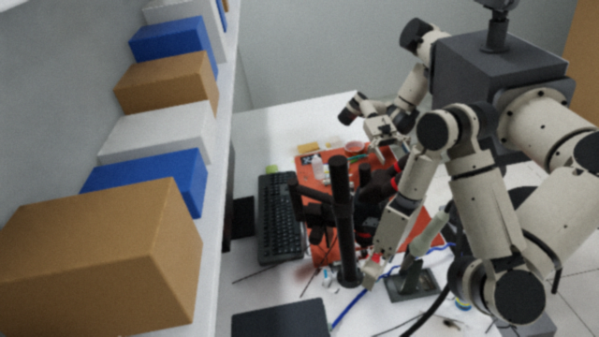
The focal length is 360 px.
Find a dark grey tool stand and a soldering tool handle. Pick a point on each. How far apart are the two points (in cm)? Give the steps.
Dark grey tool stand: at (401, 283), depth ~ 100.4 cm
Soldering tool handle: at (416, 248), depth ~ 89.1 cm
Difference in the image plane ~ 12.1 cm
Depth difference = 100.4 - 89.1 = 11.3 cm
Total distance = sqrt(difference in the image plane**2 + depth difference**2) = sqrt(12.1**2 + 11.3**2) = 16.6 cm
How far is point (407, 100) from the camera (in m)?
1.39
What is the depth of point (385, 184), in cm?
84.7
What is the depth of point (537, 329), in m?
1.31
